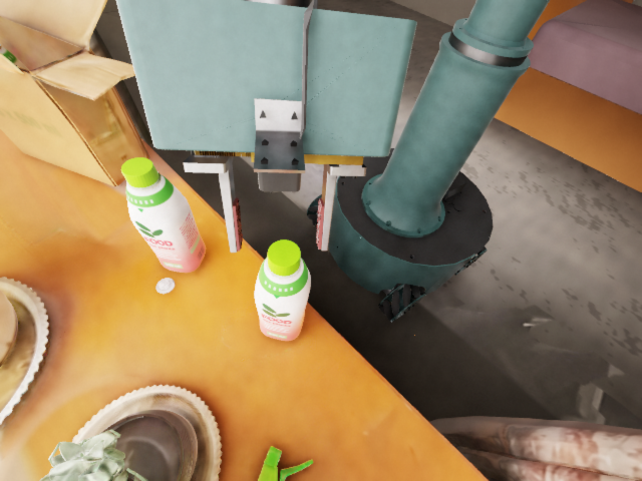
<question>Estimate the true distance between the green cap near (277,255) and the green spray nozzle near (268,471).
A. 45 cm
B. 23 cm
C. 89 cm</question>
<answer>B</answer>
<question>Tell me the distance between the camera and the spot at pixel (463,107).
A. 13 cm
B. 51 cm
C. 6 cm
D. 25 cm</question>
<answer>B</answer>
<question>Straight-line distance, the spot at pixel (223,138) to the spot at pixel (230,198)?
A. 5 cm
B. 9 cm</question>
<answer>A</answer>
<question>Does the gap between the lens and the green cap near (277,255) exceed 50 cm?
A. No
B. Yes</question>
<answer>A</answer>
